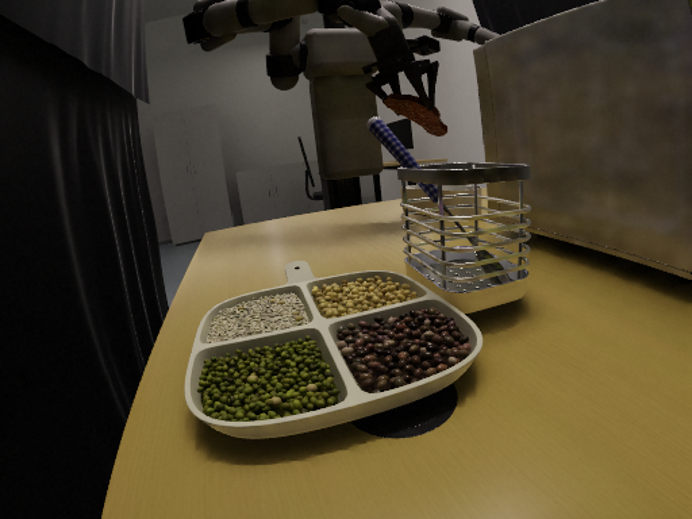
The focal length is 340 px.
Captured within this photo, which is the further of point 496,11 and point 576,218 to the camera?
point 496,11

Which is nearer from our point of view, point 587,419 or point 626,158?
point 587,419

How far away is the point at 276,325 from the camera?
22.0cm

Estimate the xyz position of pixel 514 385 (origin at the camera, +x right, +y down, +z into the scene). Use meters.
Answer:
(0.086, 0.065, 0.150)

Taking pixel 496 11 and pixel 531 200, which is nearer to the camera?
pixel 531 200

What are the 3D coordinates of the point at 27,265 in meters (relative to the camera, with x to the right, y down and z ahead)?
(-0.720, 0.014, 0.525)

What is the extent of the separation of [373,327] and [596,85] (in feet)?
0.947

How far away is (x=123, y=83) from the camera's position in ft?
3.553

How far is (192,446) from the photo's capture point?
0.436 ft

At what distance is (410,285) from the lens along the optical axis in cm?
25.6

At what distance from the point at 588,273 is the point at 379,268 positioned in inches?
8.44

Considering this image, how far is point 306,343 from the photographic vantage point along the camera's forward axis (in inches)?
7.52

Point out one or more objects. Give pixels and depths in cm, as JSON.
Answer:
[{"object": "white divided plate", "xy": [360, 406], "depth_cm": 13.2}, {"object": "silver wire basket", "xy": [461, 285], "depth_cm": 25.3}]

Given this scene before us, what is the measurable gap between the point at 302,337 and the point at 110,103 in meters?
1.479

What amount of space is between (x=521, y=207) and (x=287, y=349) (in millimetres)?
189

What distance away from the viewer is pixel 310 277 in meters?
0.286

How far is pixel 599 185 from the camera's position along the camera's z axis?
0.248 m

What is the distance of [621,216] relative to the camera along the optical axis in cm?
23.0
